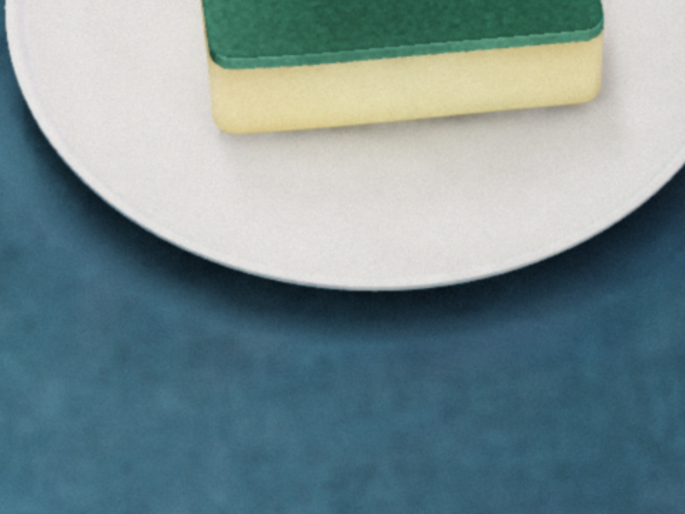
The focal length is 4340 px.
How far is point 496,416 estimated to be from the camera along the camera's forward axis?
1118mm

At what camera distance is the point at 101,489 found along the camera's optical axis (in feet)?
3.62

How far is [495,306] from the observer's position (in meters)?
1.14

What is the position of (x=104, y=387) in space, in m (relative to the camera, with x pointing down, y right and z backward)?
(0.034, -0.062, -1.124)

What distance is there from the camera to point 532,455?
3.643ft

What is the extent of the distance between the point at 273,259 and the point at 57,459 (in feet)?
0.26

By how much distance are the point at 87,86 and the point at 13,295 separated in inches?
2.62

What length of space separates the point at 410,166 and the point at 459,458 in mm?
94

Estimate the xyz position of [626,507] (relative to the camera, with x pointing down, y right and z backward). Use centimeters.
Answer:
(6.3, 7.2, -110.0)

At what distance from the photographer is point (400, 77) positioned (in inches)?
45.53

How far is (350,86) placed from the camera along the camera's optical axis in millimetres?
1157

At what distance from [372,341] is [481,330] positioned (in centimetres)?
2.9

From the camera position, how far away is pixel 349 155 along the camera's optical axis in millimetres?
1166

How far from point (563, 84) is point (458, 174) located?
0.122 ft

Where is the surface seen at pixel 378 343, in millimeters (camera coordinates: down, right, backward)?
(23, 9, -1132)

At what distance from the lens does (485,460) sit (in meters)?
1.11

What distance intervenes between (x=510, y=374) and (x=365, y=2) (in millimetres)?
109

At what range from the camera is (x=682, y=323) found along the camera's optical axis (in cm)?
113.6
